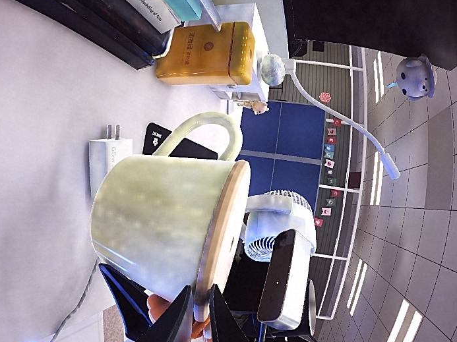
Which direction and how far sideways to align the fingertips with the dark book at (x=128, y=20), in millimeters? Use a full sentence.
The TCP must translate sideways to align with the dark book at (x=128, y=20), by 81 millimeters to the left.
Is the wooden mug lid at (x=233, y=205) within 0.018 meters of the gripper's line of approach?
No.
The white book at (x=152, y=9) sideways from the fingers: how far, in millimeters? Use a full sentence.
Relative to the jaws, the side-to-side position of the white book at (x=152, y=9) is 62 millimeters to the left.
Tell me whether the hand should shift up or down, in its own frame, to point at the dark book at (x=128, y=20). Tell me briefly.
Shift up.
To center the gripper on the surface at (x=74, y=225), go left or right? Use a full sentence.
Horizontally, the surface at (x=74, y=225) is offset from the gripper to the left.
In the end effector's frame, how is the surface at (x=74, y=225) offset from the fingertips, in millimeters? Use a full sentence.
Go 148 millimeters to the left, 32 millimeters down and 111 millimeters forward.
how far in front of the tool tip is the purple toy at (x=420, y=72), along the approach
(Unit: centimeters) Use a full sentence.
In the gripper's forward direction, the gap from the tips to the purple toy at (x=420, y=72) measures 19.5 centimeters.
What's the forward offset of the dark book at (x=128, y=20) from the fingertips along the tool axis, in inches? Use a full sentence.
For the fingertips to be even with the dark book at (x=128, y=20), the arm must advance 5.5 inches.
